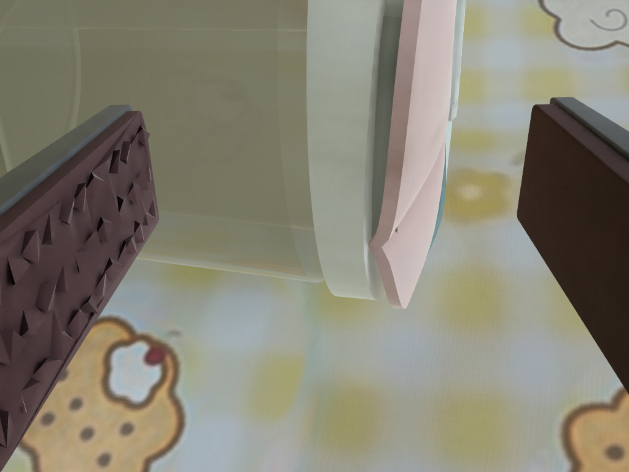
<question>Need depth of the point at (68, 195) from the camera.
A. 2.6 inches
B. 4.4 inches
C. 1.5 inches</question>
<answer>A</answer>
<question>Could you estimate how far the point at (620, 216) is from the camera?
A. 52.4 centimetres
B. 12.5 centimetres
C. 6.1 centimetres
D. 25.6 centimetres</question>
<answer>C</answer>
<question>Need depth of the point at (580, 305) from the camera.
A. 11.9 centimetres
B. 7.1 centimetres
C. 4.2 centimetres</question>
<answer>B</answer>
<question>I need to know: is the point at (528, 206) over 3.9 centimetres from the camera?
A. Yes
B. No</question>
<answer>A</answer>
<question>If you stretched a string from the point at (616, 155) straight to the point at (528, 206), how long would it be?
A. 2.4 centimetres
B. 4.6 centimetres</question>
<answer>A</answer>
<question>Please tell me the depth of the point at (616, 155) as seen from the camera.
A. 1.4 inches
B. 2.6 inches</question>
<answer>B</answer>
